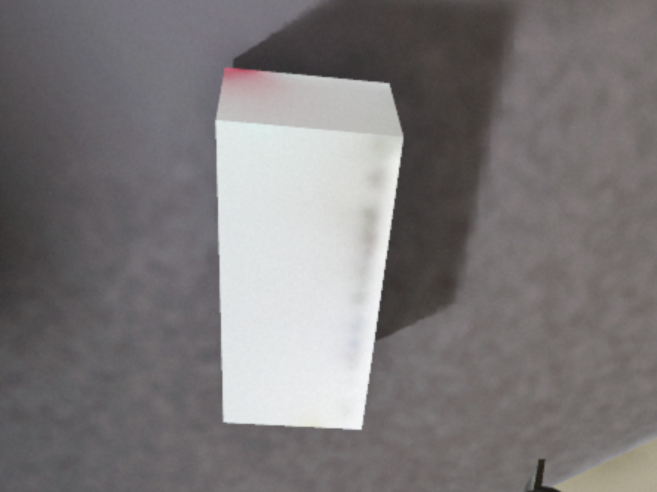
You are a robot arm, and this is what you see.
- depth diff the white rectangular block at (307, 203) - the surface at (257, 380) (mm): -21
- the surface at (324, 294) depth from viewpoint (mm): 152
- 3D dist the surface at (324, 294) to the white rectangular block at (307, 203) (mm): 19
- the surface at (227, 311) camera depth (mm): 153
